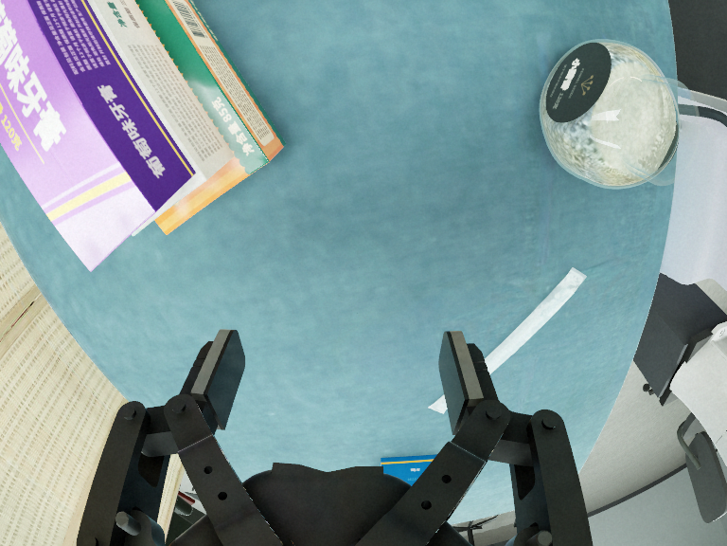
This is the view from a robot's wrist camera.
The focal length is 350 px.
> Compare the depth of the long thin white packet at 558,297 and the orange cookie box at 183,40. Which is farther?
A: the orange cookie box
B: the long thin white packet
B
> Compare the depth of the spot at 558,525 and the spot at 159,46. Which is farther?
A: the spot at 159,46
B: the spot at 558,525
A
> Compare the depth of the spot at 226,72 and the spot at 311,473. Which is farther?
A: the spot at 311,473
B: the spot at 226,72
B
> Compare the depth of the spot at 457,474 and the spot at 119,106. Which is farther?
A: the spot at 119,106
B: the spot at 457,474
A
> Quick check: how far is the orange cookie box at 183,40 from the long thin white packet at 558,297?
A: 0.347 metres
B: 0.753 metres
A
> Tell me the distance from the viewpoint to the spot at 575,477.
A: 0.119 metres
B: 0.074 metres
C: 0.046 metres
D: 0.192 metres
B
